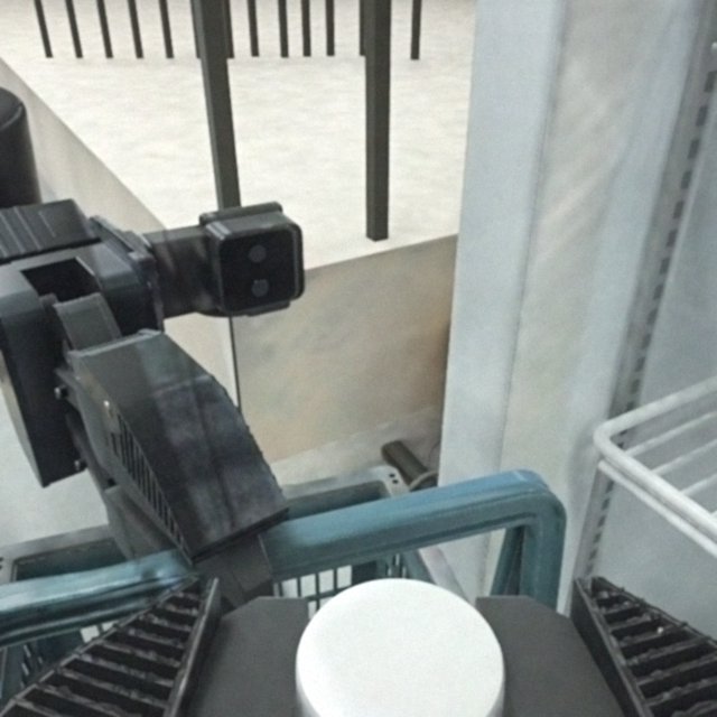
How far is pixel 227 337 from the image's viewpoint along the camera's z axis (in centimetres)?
115.0

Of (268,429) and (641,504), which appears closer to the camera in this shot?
(641,504)

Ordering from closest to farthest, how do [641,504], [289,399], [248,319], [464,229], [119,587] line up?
1. [119,587]
2. [464,229]
3. [641,504]
4. [248,319]
5. [289,399]

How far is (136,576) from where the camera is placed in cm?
17.7

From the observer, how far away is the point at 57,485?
4.099 ft

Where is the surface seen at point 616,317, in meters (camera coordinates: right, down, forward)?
(0.127, -0.020, 0.351)

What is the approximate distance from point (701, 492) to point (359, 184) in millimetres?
1126

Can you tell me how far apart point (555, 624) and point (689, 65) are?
263 millimetres

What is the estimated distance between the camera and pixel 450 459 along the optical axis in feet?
1.278

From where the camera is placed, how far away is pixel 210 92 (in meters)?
1.002

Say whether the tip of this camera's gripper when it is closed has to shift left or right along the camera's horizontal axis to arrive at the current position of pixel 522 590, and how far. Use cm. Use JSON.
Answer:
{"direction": "right", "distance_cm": 4.6}

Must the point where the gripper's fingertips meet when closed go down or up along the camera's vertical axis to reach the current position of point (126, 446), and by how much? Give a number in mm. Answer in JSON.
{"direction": "up", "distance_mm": 23}

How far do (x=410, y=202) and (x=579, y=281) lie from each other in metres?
1.116

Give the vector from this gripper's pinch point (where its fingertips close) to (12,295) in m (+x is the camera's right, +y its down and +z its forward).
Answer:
(-0.122, -0.067, 0.112)

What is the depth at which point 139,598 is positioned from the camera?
180 mm

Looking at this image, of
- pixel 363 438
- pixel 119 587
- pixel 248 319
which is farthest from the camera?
pixel 363 438

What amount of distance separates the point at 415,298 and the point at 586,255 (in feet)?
3.206

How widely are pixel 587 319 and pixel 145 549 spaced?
22.8 centimetres

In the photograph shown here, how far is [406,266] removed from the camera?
49.05 inches

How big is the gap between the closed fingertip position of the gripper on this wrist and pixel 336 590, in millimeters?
293

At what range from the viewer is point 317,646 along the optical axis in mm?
102

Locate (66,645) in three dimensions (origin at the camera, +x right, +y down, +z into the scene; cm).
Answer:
(-15.0, 14.7, 36.6)

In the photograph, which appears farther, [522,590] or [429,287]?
[429,287]

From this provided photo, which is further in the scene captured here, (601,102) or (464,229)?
(464,229)

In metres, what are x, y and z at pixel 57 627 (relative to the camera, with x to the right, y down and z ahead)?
(-0.074, 0.066, 0.175)

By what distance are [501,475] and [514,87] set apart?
15.5 cm

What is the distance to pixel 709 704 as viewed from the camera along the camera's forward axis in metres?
0.089
